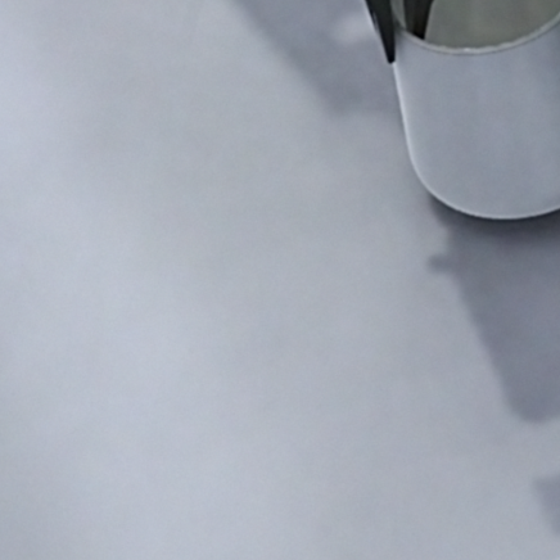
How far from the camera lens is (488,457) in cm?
105.6

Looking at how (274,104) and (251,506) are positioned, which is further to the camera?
(274,104)

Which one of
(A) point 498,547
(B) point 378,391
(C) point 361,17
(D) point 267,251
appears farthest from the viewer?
(C) point 361,17

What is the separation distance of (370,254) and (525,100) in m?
0.11

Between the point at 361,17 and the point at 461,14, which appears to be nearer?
the point at 461,14

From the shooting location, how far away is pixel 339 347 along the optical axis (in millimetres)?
1117

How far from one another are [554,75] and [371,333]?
0.13 m

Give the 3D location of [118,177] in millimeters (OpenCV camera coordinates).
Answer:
(-72, -45, 1224)

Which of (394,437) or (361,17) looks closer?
(394,437)

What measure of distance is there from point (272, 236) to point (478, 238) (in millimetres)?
90

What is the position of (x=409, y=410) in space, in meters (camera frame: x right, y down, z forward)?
(0.051, 0.051, 1.083)

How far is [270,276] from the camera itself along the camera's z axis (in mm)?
1156

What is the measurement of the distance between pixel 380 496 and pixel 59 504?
13.0 centimetres

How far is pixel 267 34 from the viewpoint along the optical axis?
1.28m

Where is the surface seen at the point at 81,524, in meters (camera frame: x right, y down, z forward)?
(-0.078, 0.096, 1.076)

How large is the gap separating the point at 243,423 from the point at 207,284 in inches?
3.37

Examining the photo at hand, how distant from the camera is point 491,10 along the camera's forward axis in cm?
116.6

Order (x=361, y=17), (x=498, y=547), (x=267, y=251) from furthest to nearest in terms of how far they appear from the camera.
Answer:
(x=361, y=17) > (x=267, y=251) > (x=498, y=547)

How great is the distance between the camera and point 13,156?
1.25 metres

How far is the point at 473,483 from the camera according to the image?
3.440ft

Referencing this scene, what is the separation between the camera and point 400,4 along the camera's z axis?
1.13m

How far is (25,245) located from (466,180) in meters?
0.21

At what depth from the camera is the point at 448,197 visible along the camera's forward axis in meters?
1.14
